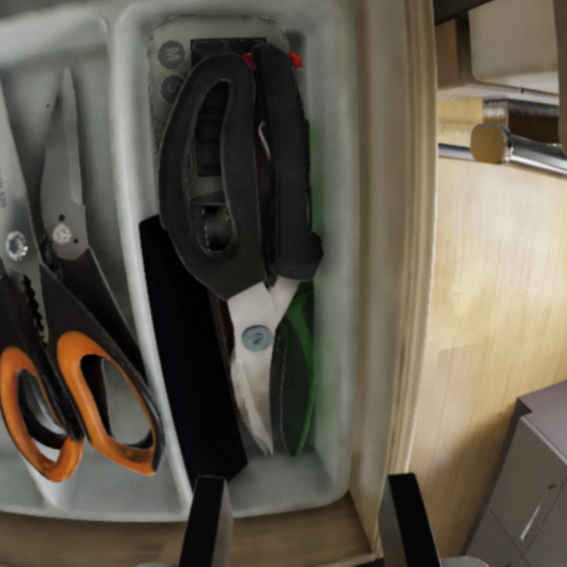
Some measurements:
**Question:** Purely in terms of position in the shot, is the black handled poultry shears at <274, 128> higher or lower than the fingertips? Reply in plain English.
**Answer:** The black handled poultry shears at <274, 128> is higher in the shot.

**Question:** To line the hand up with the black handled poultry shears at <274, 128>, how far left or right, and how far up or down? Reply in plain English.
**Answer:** 0.5 in to the left and 3.5 in up in the gripper frame.

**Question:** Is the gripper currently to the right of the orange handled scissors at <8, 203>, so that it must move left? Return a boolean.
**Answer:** True

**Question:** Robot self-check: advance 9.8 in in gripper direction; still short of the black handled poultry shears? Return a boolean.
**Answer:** False

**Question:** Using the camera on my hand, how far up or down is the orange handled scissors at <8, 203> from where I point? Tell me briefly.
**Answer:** Roughly 2.5 in up.

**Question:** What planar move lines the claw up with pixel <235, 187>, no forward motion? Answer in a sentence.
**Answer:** Jog 1.1 in to the left and 2.5 in up.

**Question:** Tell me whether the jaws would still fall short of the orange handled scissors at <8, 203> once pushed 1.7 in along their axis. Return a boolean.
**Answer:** True

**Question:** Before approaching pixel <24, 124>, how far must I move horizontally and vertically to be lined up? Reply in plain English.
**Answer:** 5.7 in to the left and 3.9 in up in the gripper frame.

